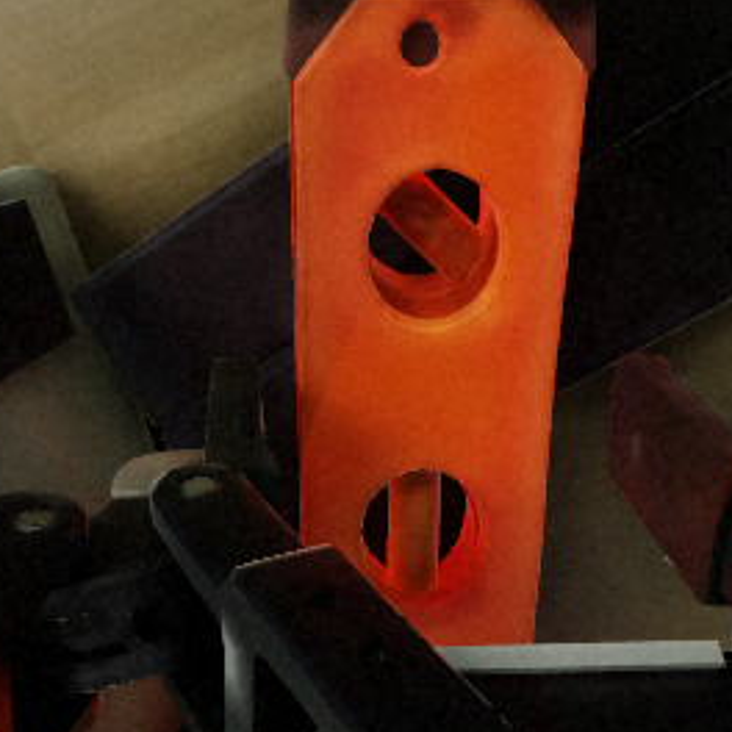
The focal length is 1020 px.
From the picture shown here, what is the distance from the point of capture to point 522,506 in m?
0.17

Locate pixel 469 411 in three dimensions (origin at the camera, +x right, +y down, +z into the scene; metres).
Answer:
(0.016, 0.007, 0.165)

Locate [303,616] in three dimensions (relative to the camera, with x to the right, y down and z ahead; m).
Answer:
(-0.006, 0.022, 0.093)

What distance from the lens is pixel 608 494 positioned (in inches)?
8.15

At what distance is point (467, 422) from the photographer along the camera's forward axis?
16.6cm

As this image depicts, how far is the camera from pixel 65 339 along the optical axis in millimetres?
181

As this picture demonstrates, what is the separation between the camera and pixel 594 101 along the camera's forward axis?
168 mm

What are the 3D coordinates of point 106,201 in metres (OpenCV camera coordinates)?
(-0.053, -0.034, 0.203)

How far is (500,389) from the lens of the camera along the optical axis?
0.535 feet

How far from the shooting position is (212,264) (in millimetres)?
186

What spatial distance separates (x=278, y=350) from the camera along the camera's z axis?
0.625 feet

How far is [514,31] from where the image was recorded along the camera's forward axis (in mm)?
137
